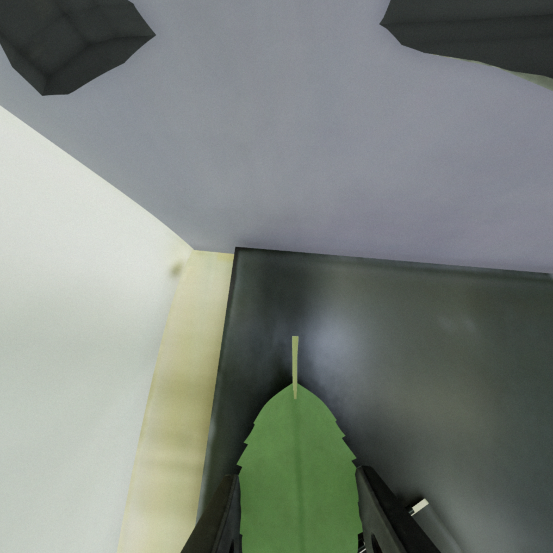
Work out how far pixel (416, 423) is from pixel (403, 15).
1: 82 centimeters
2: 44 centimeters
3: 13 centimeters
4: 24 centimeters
3
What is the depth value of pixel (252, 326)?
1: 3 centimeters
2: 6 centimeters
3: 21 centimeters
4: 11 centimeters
4
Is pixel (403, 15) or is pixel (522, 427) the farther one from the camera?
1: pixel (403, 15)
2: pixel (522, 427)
2
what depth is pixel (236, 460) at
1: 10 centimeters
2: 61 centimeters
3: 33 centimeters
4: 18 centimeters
1
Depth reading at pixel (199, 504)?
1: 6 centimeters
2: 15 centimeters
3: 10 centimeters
3
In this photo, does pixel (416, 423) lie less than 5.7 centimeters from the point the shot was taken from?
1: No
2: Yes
1
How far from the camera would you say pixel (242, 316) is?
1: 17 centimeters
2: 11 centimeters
2
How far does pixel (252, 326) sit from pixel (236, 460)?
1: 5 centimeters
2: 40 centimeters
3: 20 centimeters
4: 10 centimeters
1
